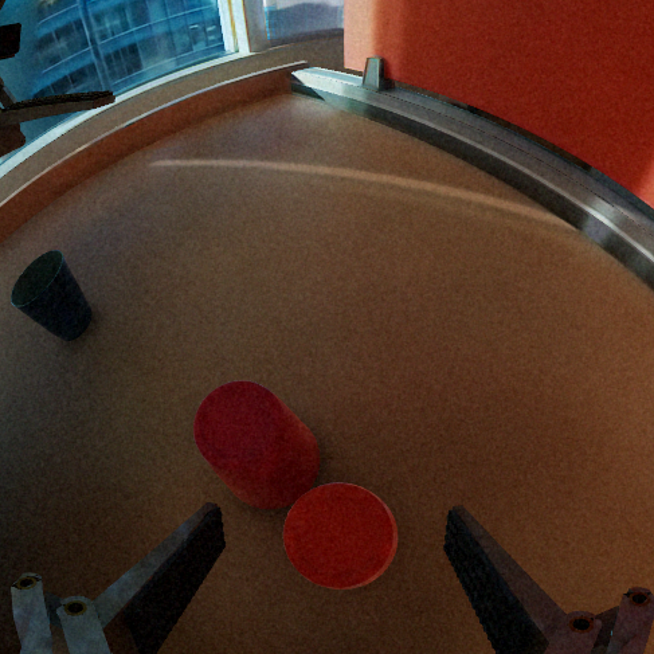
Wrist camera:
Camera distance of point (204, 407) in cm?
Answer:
18.4 cm
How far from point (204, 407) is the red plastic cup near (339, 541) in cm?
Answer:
10.2 cm
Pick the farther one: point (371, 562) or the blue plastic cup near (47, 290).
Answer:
the blue plastic cup near (47, 290)
